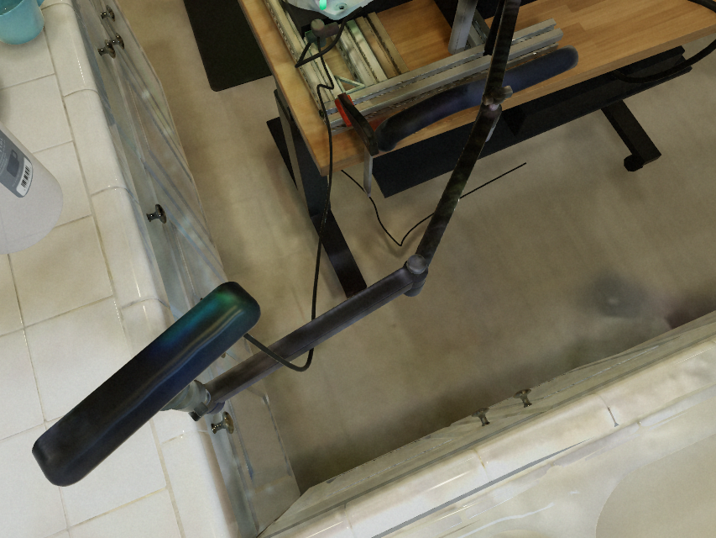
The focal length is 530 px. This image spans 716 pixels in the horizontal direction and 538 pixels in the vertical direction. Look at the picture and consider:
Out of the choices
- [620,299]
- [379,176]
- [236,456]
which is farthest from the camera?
[620,299]

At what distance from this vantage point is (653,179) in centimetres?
172.8

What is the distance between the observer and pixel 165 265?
2.630ft

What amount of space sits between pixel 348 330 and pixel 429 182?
21.83 inches

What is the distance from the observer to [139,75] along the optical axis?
4.301 ft

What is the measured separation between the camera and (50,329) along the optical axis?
614mm

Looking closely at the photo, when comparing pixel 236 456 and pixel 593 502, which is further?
pixel 236 456

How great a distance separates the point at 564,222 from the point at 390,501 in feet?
4.404

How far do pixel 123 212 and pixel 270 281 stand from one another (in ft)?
3.123

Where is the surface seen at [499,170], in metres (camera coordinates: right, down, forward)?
(0.467, -0.327, 1.734)

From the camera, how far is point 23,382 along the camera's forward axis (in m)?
0.595

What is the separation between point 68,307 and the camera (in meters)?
0.622

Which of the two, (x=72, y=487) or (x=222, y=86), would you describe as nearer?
(x=72, y=487)

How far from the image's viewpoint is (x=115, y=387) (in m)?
0.361

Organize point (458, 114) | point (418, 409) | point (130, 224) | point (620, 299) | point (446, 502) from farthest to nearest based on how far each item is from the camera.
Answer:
point (620, 299) → point (418, 409) → point (458, 114) → point (130, 224) → point (446, 502)

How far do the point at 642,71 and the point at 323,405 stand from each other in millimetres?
1185

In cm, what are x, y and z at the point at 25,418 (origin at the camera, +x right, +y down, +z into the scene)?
(-36.0, 16.2, 58.2)

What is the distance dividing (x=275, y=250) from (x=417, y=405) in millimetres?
632

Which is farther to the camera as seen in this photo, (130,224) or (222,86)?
(222,86)

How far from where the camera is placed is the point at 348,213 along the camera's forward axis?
1.680 meters

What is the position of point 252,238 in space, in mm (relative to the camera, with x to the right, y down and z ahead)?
(-328, -95, 1651)

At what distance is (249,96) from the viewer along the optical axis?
1.818 m

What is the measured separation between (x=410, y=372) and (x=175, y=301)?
888 millimetres
